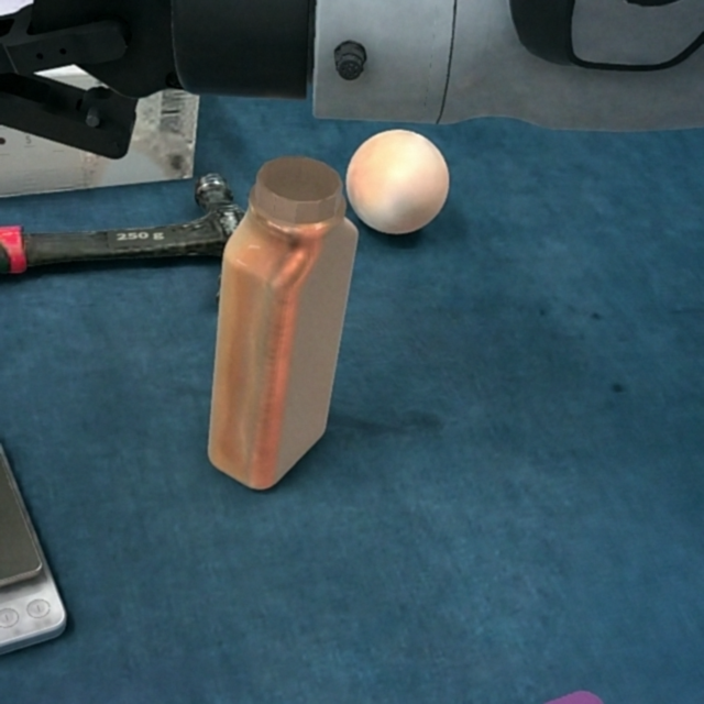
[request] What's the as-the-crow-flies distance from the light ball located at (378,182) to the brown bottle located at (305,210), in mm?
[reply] 229 millimetres.
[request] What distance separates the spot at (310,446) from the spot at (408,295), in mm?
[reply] 147 millimetres.
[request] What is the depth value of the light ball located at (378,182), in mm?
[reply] 693 millimetres.
